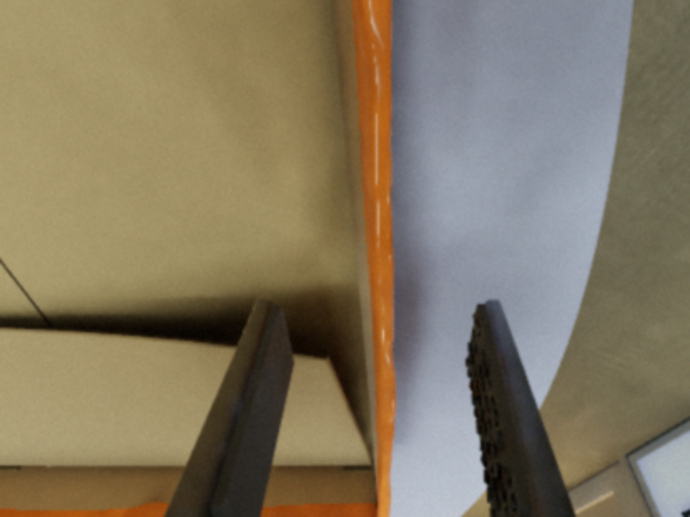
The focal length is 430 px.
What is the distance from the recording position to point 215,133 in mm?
123

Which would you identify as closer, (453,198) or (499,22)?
(499,22)

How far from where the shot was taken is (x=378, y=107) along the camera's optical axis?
0.272 ft

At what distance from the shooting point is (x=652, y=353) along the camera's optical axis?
124.5cm

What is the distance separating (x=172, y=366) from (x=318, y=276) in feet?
0.225

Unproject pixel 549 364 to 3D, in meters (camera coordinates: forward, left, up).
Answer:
(0.186, -0.094, -0.049)

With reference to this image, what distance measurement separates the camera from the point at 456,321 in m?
0.172

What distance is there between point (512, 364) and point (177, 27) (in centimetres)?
11.1

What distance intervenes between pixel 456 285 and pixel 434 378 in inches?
2.37

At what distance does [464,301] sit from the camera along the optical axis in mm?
165

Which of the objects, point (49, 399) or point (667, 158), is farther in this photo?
point (667, 158)

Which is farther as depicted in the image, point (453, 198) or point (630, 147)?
point (630, 147)

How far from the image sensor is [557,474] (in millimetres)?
72

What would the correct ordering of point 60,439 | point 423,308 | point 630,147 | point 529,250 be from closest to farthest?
point 529,250 < point 423,308 < point 60,439 < point 630,147

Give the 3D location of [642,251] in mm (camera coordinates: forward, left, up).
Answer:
(1004, -761, 17)

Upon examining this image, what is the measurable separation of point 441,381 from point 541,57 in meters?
0.145

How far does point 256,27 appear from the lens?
0.105 meters

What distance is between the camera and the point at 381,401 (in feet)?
0.487

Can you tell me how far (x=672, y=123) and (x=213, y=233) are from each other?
1.003 m

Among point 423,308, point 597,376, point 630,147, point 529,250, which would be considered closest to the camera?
point 529,250

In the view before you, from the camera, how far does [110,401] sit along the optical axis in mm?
203

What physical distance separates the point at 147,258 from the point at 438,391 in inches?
5.48

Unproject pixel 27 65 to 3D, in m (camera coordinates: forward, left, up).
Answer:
(0.117, 0.078, 0.048)
